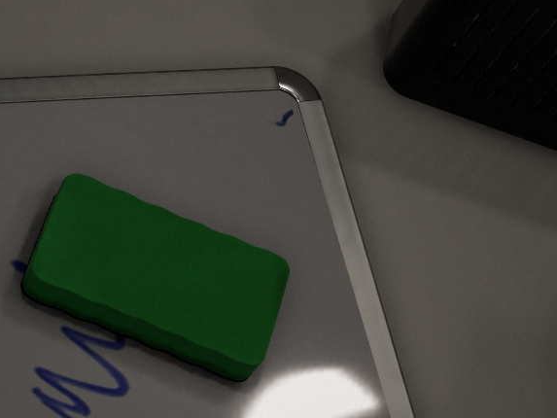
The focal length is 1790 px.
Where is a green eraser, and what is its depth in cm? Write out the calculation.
Pixel: (203, 274)
Edge pixels: (39, 230), (274, 325)
Apparent span = √((274 - 39)² + (325 - 230)²) = 253 px
Physical span ≈ 10.5 cm
Depth = focal length × physical span / apparent span = 1790 × 10.5 / 253 = 74.3 cm
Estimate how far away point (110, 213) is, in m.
0.748
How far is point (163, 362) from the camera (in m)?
0.749
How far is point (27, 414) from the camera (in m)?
0.720
